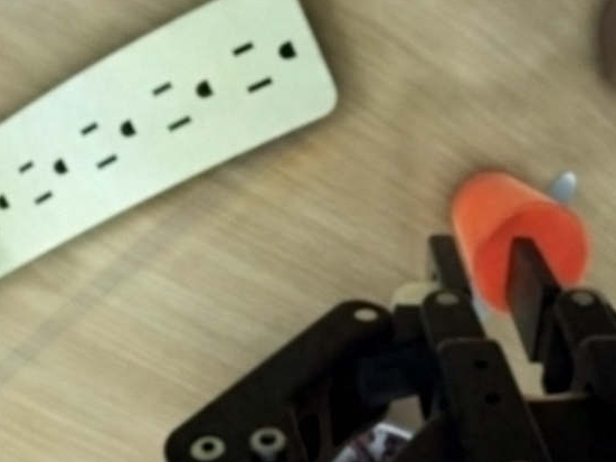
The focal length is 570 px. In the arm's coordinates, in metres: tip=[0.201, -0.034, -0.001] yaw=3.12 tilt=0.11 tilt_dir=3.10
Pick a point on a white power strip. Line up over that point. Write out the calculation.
White power strip: at (65, 162)
Spot straight below the gripper: (473, 257)
Offset right in the image: about -0.135 m
Offset up in the image: about 0.029 m
Image right, in the arm's axes = (cos(yaw), sin(yaw)) = (cos(3.12), sin(3.12)) = (-1.000, 0.022)
Image up, in the arm's axes = (-sin(yaw), cos(yaw)) = (-0.022, -1.000)
Move = offset right * image right + offset up * image up = -0.135 * (-1.000, 0.022) + 0.029 * (-0.022, -1.000) = (0.134, -0.032) m
Goal = tip + move = (0.201, -0.034) + (0.134, -0.032) = (0.335, -0.066) m
Length of the move = sqrt(0.134^2 + (-0.032)^2) = 0.138 m
Lined up already (within 0.02 m)? 0.138 >= 0.02, so no
